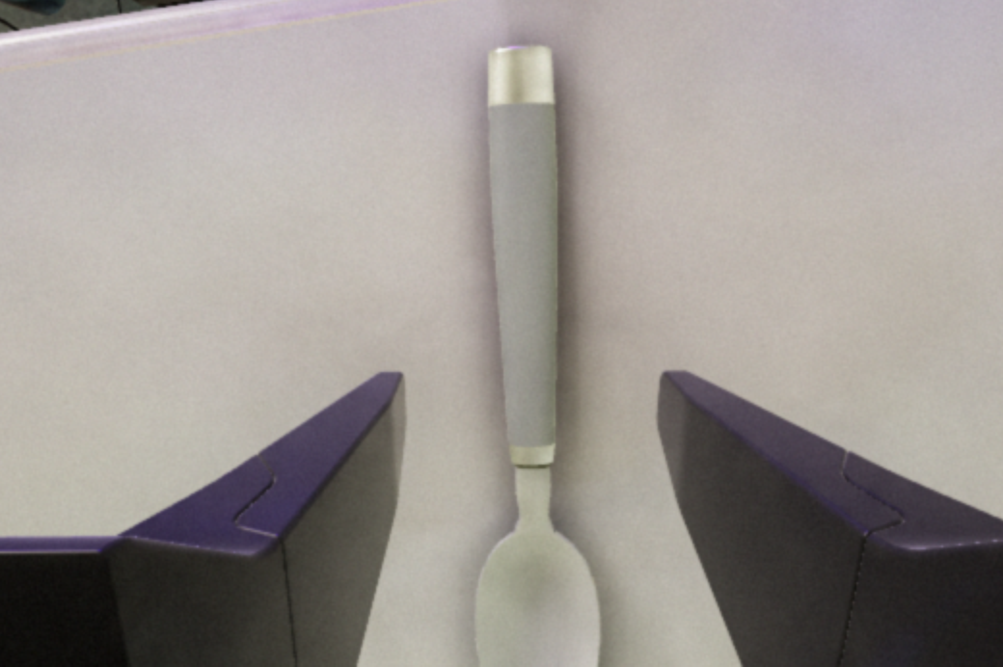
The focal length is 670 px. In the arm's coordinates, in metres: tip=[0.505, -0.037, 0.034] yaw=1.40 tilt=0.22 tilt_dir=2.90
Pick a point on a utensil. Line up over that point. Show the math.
Utensil: pixel (550, 613)
Where the gripper would land: (516, 350)
Offset right in the image ≈ 0.009 m
Offset up in the image ≈ -0.068 m
Image right, in the arm's axes = (cos(yaw), sin(yaw)) = (cos(1.40), sin(1.40)) = (0.170, 0.985)
Image up, in the arm's axes = (-sin(yaw), cos(yaw)) = (-0.985, 0.170)
Move = offset right × image right + offset up × image up = 0.009 × (0.170, 0.985) + (-0.068) × (-0.985, 0.170) = (0.069, -0.003) m
Goal = tip + move = (0.505, -0.037) + (0.069, -0.003) = (0.574, -0.040) m
Distance to move = √(0.069² + (-0.003)²) = 0.069 m
Lined up to begin with (within 0.02 m)? 0.069 ≥ 0.02, so no
